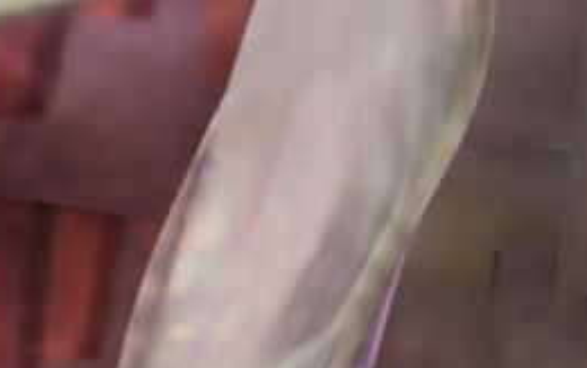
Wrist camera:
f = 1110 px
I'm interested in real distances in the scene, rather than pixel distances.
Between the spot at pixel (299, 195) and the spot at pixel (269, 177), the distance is 0.7 cm.
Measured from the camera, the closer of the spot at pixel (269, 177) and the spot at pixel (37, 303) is the spot at pixel (269, 177).
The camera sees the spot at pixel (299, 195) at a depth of 11.1 cm.
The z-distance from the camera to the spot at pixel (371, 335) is 18.1 cm.
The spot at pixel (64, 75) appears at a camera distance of 13.6 cm.
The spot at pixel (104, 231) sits 15.6 cm from the camera.
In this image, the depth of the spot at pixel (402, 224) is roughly 15.0 cm.
